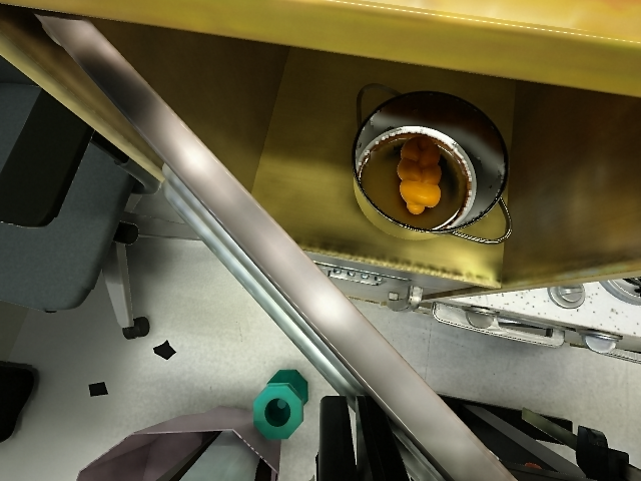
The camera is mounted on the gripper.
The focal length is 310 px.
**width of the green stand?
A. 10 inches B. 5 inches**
B

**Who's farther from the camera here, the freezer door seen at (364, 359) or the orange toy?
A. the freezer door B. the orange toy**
B

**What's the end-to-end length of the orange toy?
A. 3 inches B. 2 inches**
A

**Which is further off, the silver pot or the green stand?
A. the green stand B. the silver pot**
A

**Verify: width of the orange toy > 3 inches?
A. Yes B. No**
B

